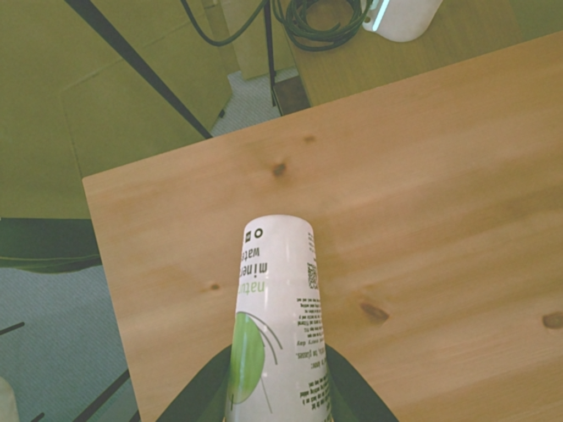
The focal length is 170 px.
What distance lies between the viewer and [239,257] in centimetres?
21.2

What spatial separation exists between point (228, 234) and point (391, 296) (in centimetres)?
21.0

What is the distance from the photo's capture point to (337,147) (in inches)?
8.62

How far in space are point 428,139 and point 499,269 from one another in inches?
6.99

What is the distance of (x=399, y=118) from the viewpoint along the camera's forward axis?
220 millimetres

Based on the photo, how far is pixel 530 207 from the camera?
21.3 cm

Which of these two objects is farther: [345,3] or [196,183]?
[345,3]

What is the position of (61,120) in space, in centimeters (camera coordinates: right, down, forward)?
(-54.3, -22.3, 42.9)

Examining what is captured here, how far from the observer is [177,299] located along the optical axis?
0.210 meters

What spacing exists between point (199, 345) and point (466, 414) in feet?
1.048

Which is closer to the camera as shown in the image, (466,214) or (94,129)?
(466,214)

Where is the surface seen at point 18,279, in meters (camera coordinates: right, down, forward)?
(-1.436, 0.377, 0.949)

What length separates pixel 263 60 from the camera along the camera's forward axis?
2.930 ft

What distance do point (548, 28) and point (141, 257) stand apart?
1220 millimetres

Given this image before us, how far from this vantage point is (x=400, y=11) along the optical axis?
1.150 feet

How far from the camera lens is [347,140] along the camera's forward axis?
219mm

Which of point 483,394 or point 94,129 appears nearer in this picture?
point 483,394
